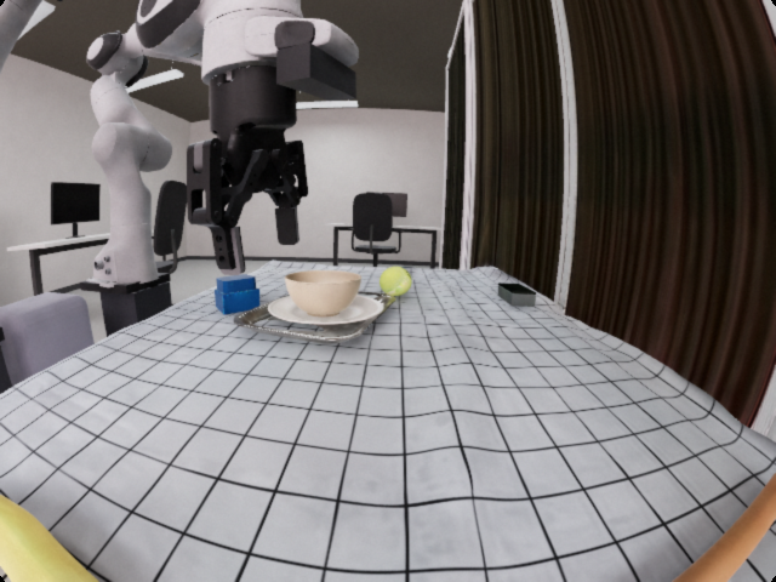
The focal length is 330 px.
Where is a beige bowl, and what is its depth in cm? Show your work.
Position in the image: (313, 285)
Endpoints: (288, 294), (357, 294)
Apparent size = 357 - 288 = 69 px
Real size: about 10.2 cm
Depth = focal length * real size / apparent size = 330 * 10.2 / 69 = 48.8 cm
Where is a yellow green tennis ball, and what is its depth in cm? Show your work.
Position in the image: (394, 284)
Endpoints: (379, 281), (411, 281)
Apparent size = 411 - 379 = 32 px
Real size: about 6.4 cm
Depth = focal length * real size / apparent size = 330 * 6.4 / 32 = 66.0 cm
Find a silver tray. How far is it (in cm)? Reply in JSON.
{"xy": [353, 329], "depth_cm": 45.5}
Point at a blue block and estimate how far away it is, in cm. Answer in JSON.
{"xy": [227, 301], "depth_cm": 49.1}
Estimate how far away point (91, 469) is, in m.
0.133
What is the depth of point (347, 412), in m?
0.257
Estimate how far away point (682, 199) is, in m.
0.311
